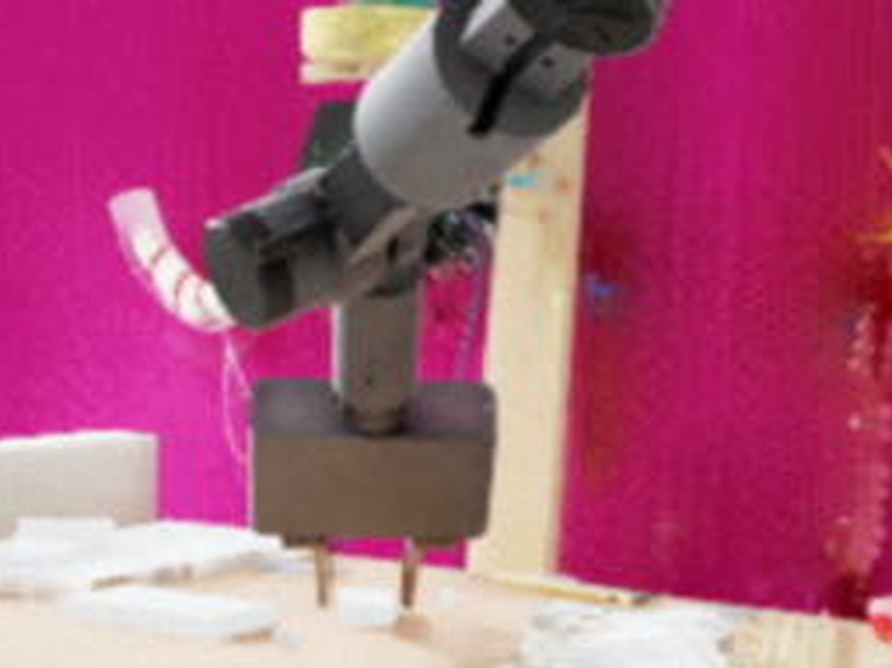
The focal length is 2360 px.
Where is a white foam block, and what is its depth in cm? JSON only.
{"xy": [134, 613], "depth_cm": 137.3}
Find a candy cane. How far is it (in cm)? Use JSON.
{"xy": [155, 250], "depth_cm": 187.6}
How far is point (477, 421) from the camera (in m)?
1.307
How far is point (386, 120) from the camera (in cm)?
101.4
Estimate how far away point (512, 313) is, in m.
1.611
